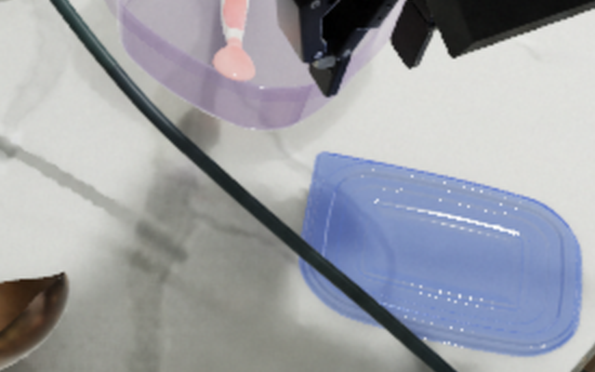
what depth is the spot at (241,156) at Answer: Approximately 93.1cm
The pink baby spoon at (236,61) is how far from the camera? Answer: Approximately 90.4cm
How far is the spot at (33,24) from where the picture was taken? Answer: Approximately 97.3cm
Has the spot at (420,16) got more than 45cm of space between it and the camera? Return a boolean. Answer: True
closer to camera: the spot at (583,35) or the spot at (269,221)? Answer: The spot at (269,221)
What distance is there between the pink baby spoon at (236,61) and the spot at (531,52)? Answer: Approximately 22.8cm
